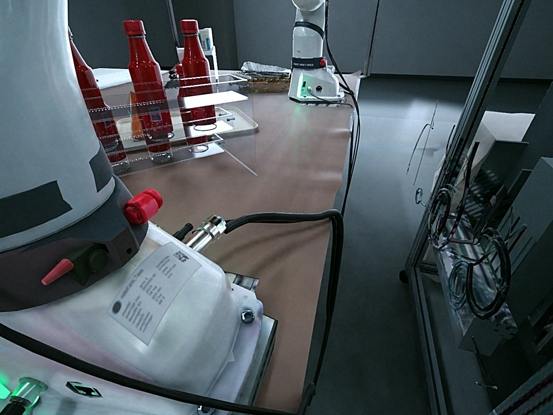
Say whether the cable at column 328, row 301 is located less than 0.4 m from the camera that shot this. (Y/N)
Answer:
N
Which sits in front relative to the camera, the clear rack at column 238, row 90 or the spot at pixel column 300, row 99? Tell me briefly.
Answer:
The clear rack at column 238, row 90 sits closer.
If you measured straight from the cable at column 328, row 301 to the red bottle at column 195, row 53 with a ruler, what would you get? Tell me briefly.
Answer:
The distance is about 0.522 m.
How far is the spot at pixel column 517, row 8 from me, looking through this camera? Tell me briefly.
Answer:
0.645 m.
